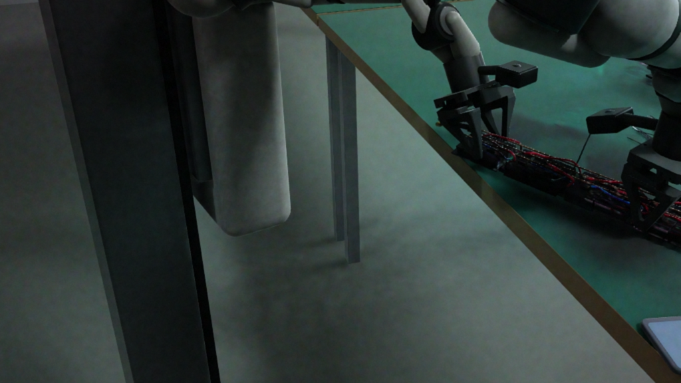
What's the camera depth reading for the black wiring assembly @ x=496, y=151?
39.7 inches.

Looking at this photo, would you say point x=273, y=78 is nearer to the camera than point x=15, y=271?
Yes.

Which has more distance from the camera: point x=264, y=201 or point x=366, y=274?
Point x=366, y=274.

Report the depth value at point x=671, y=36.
21.6 inches.

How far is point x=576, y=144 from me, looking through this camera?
43.5 inches.

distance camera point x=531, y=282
81.9 inches.

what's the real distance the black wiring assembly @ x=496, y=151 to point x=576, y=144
7.0 inches.

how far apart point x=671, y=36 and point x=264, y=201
19.0 inches.

